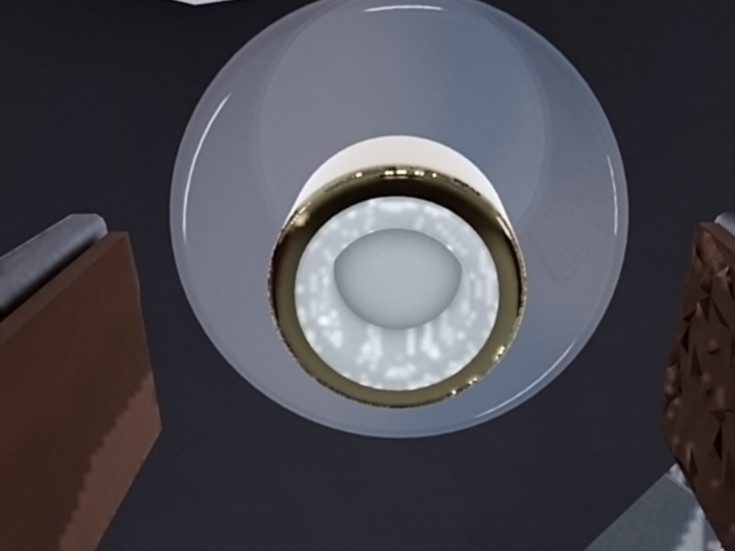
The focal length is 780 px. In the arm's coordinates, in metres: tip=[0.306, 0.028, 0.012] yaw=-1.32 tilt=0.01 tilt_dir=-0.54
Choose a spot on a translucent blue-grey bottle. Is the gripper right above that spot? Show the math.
Translucent blue-grey bottle: at (338, 200)
Spot straight below the gripper: (407, 280)
Error right in the image: about -0.008 m
Error up in the image: about 0.013 m
Image right, in the arm's axes = (cos(yaw), sin(yaw)) = (cos(-1.32), sin(-1.32)) = (0.248, -0.969)
Image up, in the arm's axes = (-sin(yaw), cos(yaw)) = (0.969, 0.248)
Move = error right * image right + error up * image up = -0.008 * (0.248, -0.969) + 0.013 * (0.969, 0.248) = (0.011, 0.011) m
Target = tip + move = (0.306, 0.028) + (0.011, 0.011) = (0.317, 0.039) m
Distance to move = sqrt(0.011^2 + 0.011^2) = 0.016 m
Lined up (within 0.02 m)? 0.016 < 0.02, so yes
